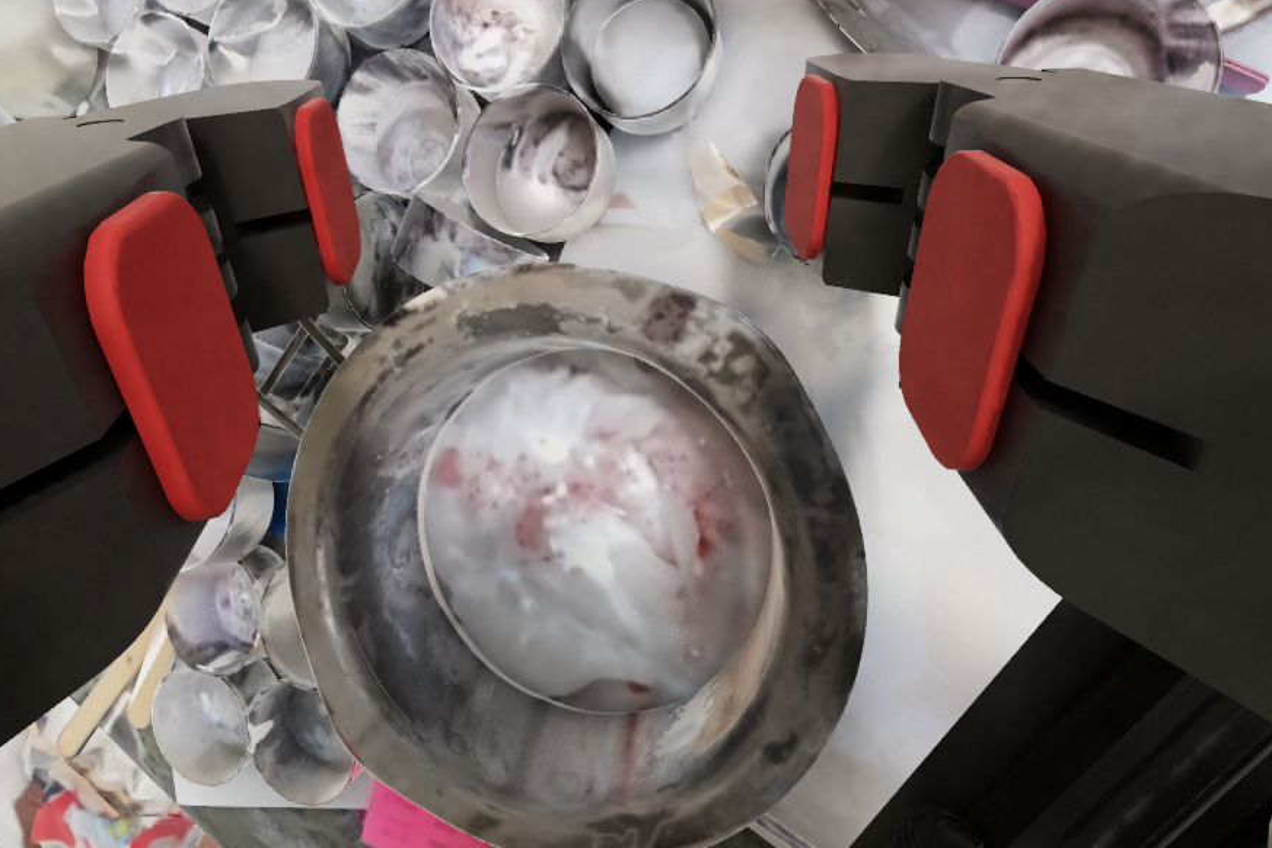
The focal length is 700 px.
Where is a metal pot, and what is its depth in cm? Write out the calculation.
Location: (520, 762)
Opposite edges: (285, 555), (865, 555)
Size in the image = 865 − 285 = 580 px
Real size ≈ 14.2 cm
Depth = focal length × real size / size in the image = 700 × 14.2 / 580 = 17.1 cm
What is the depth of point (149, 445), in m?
0.070
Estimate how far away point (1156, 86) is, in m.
0.093
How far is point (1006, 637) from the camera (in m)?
0.182
